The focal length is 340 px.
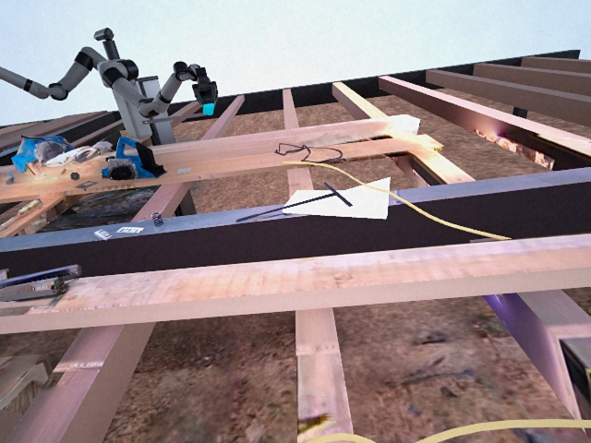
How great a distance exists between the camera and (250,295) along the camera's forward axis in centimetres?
74.5

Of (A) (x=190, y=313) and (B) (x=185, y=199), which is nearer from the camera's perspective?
(A) (x=190, y=313)

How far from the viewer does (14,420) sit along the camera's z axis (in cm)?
138.6

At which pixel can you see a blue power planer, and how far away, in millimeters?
(116,168), 1343 millimeters

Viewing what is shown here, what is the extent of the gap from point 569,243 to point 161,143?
1986mm

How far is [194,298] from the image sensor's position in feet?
2.477

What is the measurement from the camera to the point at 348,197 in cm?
99.0

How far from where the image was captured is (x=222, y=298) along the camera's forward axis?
0.750m

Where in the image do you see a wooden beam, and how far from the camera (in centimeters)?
(114, 293), 80.9 centimeters

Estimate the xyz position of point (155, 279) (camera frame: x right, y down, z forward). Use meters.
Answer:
(-0.350, 0.144, 0.845)

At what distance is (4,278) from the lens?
905mm

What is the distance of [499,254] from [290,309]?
1.608 ft

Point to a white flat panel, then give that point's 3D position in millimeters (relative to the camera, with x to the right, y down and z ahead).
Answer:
(377,201), at (228, -55, 941)

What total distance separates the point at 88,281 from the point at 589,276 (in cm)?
116.5

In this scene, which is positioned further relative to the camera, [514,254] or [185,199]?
[185,199]

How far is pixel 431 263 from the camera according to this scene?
76.6 cm

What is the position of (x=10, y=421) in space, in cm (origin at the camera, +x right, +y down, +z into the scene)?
(-116.0, 81.4, 137.5)

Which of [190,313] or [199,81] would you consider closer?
[190,313]

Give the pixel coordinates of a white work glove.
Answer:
(64, 160)

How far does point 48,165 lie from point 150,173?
1.758 feet

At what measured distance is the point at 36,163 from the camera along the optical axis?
1510 mm
